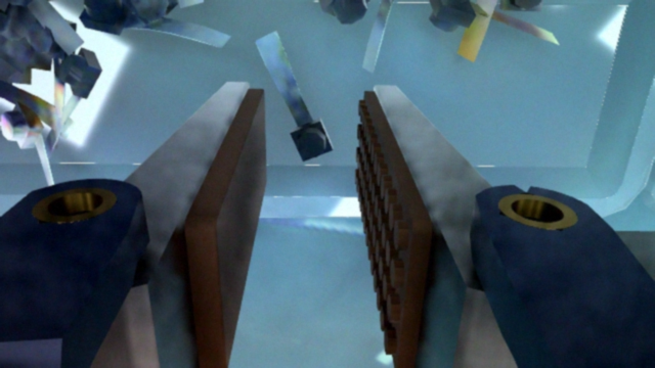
distant one of the spot at pixel [56, 104], the spot at pixel [385, 303] - The spot at pixel [56, 104].
est. distance the spot at pixel [455, 211] to the spot at pixel [56, 104] - 96 mm.
the spot at pixel [455, 211] distance to camera - 50 mm.
